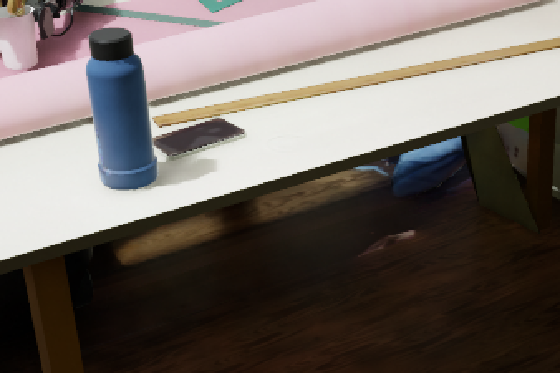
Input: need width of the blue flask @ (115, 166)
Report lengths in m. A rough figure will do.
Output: 0.1
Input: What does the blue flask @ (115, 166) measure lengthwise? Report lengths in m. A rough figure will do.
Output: 0.2
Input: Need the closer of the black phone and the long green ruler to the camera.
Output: black phone
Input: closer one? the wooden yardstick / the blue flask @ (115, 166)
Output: blue flask
